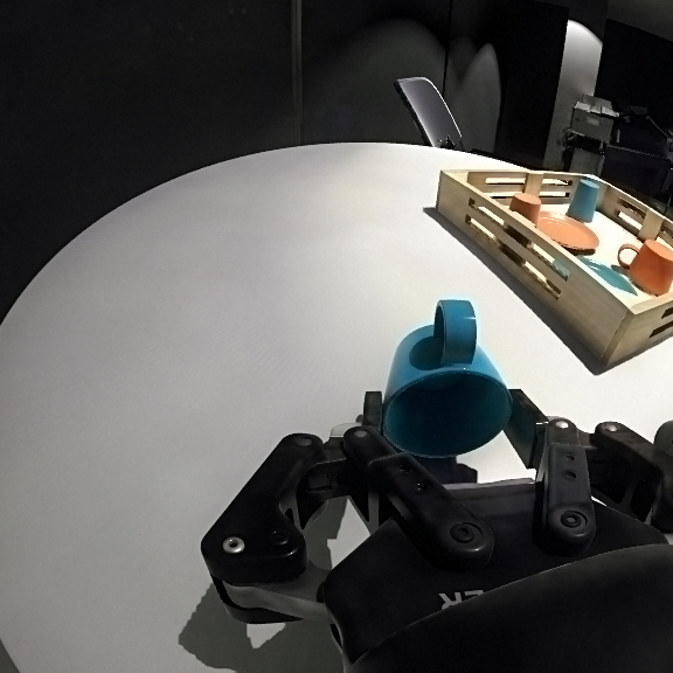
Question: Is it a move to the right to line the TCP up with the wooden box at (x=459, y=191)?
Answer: yep

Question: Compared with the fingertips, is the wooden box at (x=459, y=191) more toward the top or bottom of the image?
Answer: The wooden box at (x=459, y=191) is nearer the top of the image than the fingertips.

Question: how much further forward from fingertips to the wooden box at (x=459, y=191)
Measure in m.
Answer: In the pointing direction, the distance still to close between the jaws and the wooden box at (x=459, y=191) is 0.244 m.

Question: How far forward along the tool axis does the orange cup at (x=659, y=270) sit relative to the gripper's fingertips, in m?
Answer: The along-axis distance from the fingertips to the orange cup at (x=659, y=270) works out to 0.159 m.

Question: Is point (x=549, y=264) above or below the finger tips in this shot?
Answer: In the shot, point (x=549, y=264) is above the finger tips.

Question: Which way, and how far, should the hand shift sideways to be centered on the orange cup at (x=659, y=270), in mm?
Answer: Relative to the jaws, the side-to-side position of the orange cup at (x=659, y=270) is 269 mm right.

